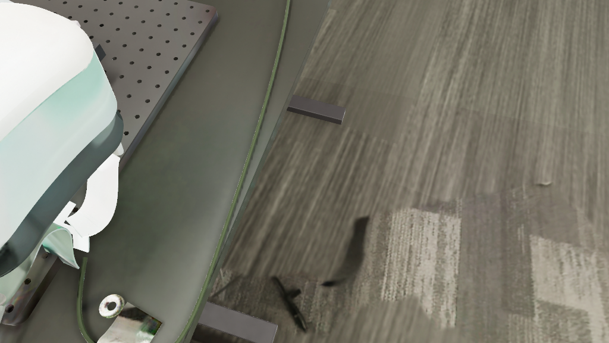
(1) I want the one farther from the camera, the spot at (41,32) or the spot at (7,314).
Solution: The spot at (7,314)
(2) I want the one farther from the camera, the spot at (89,10) or the spot at (72,289).
Solution: The spot at (89,10)
(3) I want the one farther from the camera, the washer at pixel (119,307) or the spot at (152,0).
Solution: The spot at (152,0)
